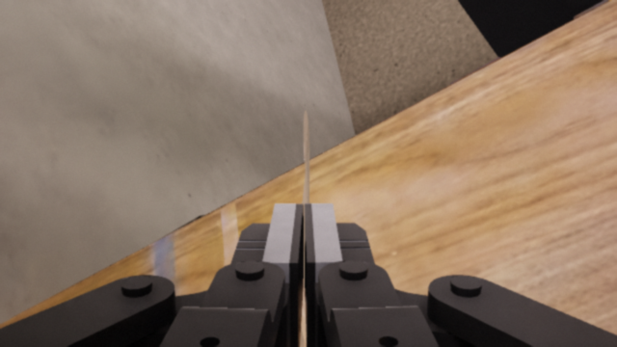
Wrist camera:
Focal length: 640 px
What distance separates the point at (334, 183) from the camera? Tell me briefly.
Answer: Roughly 38 centimeters from the viewpoint.
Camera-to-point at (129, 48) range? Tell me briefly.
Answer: 92 centimeters from the camera.
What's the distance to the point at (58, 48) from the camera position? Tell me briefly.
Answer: Roughly 79 centimeters from the viewpoint.
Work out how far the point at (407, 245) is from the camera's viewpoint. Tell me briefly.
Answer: Close to 33 centimeters.
